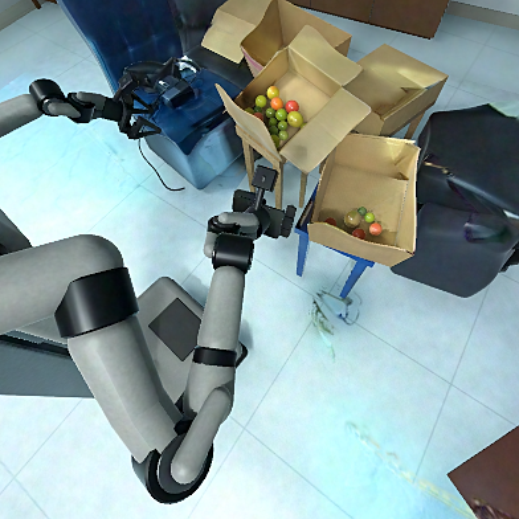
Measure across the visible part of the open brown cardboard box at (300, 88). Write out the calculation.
True span ≈ 43.1 cm
Opposite edges: (253, 137), (337, 51)
Span in pixels = √((337 − 253)² + (137 − 51)²) = 120 px
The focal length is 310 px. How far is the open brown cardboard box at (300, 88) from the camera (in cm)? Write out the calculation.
Depth = focal length × true span / span in pixels = 310 × 43.1 / 120 = 111.3 cm
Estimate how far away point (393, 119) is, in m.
1.246
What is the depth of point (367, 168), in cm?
117.7
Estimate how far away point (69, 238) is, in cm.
36.6
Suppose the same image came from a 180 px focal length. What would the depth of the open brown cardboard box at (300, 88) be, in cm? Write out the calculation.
Depth = focal length × true span / span in pixels = 180 × 43.1 / 120 = 64.7 cm
